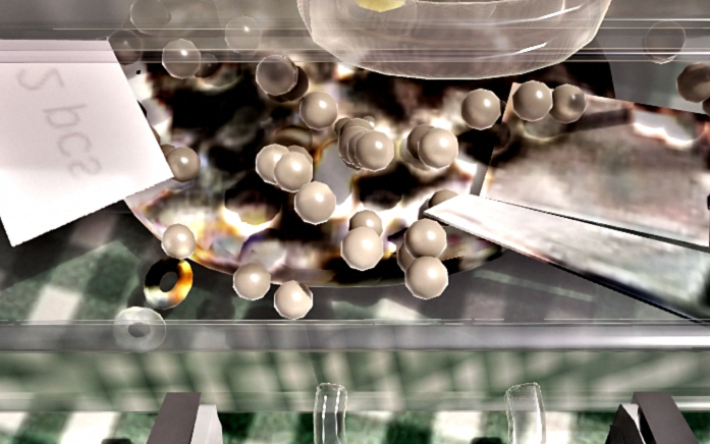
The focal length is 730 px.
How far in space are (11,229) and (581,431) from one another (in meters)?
0.096

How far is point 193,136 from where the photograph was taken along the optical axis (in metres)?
0.123

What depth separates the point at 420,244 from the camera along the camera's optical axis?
9.9cm

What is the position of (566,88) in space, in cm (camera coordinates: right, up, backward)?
(3.2, 2.0, -11.1)

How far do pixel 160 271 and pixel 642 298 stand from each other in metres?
0.075

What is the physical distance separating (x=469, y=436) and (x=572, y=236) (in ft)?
0.123

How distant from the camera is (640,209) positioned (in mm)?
113

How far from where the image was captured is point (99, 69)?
117 mm

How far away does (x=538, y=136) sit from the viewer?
0.117 metres

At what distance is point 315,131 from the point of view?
12.1 cm

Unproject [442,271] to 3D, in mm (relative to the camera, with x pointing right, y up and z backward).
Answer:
(12, -7, -98)

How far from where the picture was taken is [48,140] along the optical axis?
11.5cm

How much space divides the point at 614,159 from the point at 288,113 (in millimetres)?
53

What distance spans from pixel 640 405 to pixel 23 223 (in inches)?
3.61

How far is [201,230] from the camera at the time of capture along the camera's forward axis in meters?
0.119

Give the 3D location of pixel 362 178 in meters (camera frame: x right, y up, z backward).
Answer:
(0.001, 0.007, -0.119)

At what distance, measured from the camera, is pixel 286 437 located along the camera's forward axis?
0.394 ft
